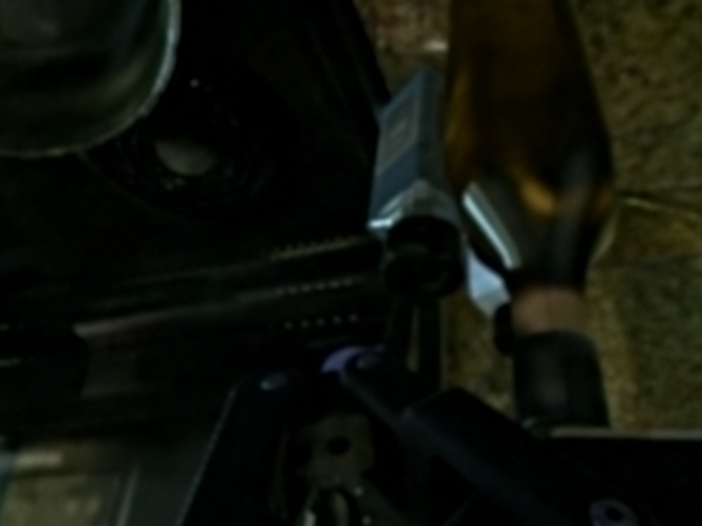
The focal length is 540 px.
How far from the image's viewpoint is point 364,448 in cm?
11.2

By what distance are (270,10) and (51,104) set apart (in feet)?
0.510

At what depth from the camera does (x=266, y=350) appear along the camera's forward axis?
0.567 metres

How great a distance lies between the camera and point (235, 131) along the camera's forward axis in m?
0.431

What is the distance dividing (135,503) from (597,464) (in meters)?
0.481

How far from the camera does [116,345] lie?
64.7cm

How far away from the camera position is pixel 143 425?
516 mm

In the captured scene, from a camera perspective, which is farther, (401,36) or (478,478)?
(401,36)

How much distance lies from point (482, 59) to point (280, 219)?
31.2 cm

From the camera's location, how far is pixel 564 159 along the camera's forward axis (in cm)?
20.1

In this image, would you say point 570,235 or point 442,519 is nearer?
point 442,519

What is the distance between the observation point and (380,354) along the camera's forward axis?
116mm

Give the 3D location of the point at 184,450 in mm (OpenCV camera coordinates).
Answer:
(-137, 159, 486)

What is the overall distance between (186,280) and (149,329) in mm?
68

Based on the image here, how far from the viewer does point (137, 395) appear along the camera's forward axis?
60.0 cm

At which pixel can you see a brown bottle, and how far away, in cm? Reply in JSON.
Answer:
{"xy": [505, 175], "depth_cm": 20.8}

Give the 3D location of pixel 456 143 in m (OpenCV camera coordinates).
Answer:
(0.046, -0.051, 0.228)
